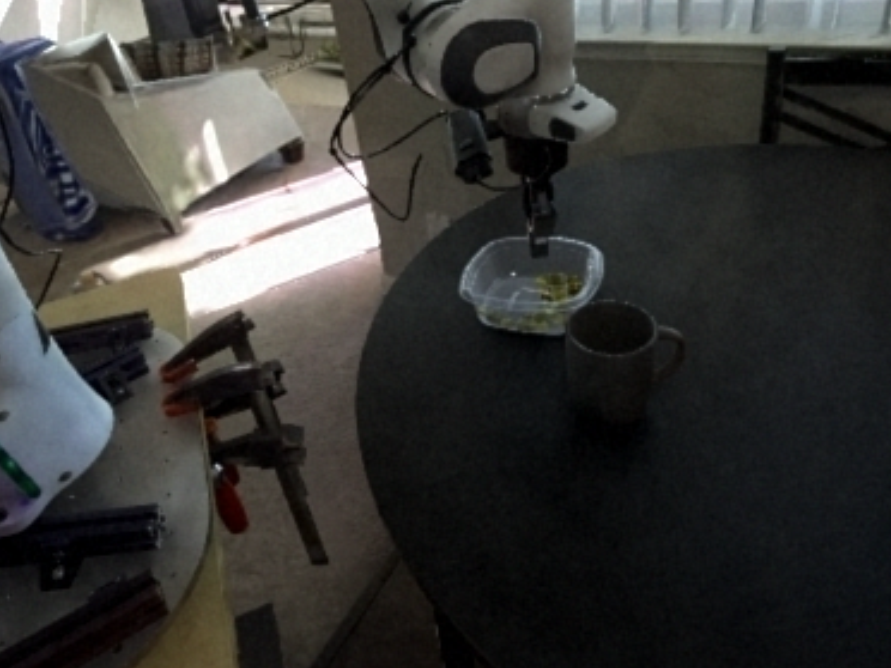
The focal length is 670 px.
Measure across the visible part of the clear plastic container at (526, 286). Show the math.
Physical size ≈ 16.9 cm
Edge pixels: (460, 286), (598, 286)
Apparent size = 598 - 460 = 138 px
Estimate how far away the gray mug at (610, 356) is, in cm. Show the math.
Physical size ≈ 11.6 cm
Edge pixels: (574, 403), (646, 313)
Apparent size = sqrt((646 - 574)^2 + (403 - 313)^2) = 115 px
Distance from the camera = focal length * physical size / apparent size = 670 * 11.6 / 115 = 67.6 cm
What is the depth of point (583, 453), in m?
0.668
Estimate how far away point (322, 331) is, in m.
2.146
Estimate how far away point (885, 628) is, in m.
0.495
